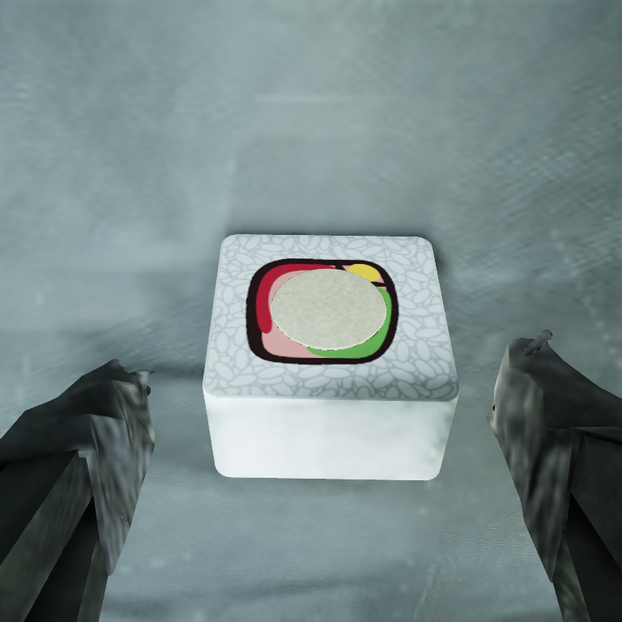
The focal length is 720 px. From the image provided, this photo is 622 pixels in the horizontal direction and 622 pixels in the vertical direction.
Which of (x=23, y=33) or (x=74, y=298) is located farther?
(x=74, y=298)

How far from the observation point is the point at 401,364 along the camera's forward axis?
0.108 metres

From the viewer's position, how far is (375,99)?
11.1 centimetres

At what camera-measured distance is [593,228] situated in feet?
0.421

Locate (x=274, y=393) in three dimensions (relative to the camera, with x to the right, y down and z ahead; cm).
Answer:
(-0.5, 1.2, 10.4)

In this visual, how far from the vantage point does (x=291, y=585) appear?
23.7 centimetres

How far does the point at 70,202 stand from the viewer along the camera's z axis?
0.411ft

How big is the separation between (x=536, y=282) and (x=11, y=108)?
9.7 cm

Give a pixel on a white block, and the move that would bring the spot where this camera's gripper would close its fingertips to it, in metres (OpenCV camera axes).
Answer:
(347, 383), offset (0.003, 0.001, -0.016)

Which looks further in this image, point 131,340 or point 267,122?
point 131,340

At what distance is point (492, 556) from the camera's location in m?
0.220

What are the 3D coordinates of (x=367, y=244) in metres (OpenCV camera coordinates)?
(0.010, -0.012, 0.127)

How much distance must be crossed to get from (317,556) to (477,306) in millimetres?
114

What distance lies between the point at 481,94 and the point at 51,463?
0.264 ft

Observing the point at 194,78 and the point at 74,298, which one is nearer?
the point at 194,78

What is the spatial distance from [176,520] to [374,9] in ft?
0.505

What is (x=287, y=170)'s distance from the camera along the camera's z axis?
120 millimetres

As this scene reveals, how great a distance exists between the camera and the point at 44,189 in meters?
0.123
